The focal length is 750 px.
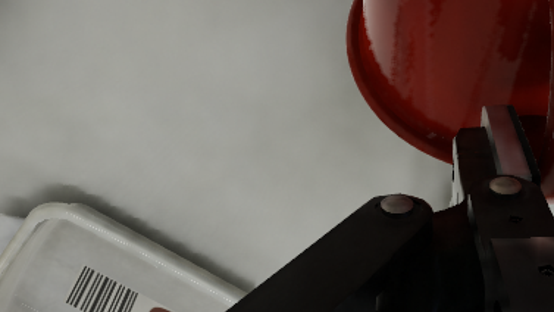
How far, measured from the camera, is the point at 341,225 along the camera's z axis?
0.116 m

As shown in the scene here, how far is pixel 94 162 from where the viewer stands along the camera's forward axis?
0.337 m

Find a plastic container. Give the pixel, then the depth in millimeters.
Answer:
(0, 256), 347 millimeters

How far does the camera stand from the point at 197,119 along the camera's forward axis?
0.318 m

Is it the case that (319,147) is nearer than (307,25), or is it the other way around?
(307,25)

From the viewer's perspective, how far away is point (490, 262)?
0.331ft

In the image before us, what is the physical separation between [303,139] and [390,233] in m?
0.204

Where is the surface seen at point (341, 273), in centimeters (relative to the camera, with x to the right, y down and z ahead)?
(0.9, 1.6, 10.5)

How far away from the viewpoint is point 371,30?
19.5 cm

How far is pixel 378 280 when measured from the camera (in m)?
0.107

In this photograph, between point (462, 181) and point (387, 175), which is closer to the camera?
point (462, 181)

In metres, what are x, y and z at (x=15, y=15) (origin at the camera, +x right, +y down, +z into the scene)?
(-0.101, -0.055, 0.302)

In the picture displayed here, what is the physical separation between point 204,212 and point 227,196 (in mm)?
14

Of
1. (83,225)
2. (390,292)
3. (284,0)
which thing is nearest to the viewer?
(390,292)

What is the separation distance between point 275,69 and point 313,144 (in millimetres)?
38

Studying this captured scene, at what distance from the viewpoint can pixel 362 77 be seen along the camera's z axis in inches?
8.20

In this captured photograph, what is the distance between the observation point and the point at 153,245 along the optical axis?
35.4 cm

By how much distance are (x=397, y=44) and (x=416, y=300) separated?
0.080 m
